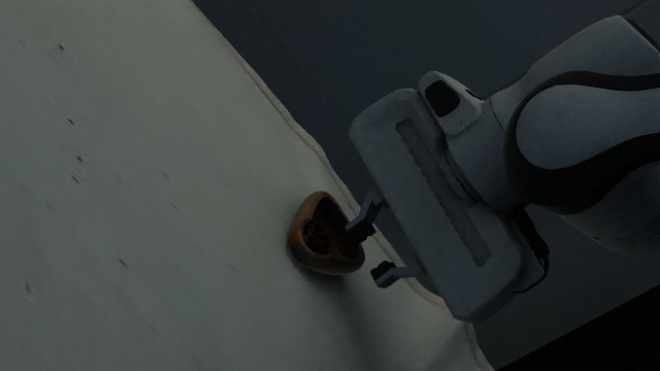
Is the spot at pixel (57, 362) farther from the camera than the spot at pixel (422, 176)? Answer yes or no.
No.
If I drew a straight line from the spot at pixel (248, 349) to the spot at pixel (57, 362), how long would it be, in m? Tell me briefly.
Approximately 0.23 meters.
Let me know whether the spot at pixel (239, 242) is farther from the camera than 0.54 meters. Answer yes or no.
Yes.
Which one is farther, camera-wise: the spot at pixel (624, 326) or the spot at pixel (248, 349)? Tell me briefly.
The spot at pixel (624, 326).
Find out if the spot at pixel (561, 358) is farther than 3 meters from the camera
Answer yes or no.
No.
